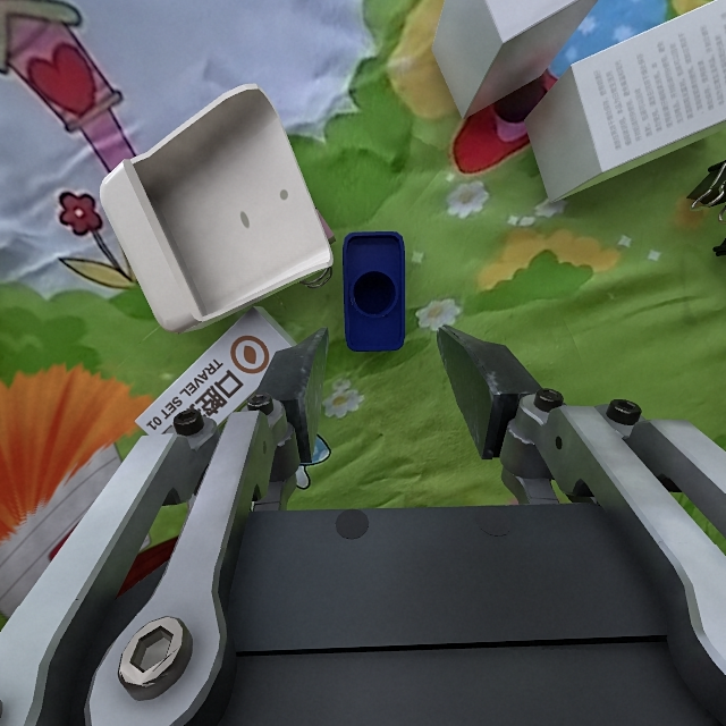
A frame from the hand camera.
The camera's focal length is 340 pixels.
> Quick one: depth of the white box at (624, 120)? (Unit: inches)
4.7 in
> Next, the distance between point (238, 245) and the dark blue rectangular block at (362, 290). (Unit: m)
0.057 m
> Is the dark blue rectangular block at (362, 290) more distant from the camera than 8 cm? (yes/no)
yes
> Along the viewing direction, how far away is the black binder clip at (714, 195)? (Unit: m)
0.151 m
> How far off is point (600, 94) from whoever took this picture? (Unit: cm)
11.9 cm
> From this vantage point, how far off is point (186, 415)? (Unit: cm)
6.7 cm
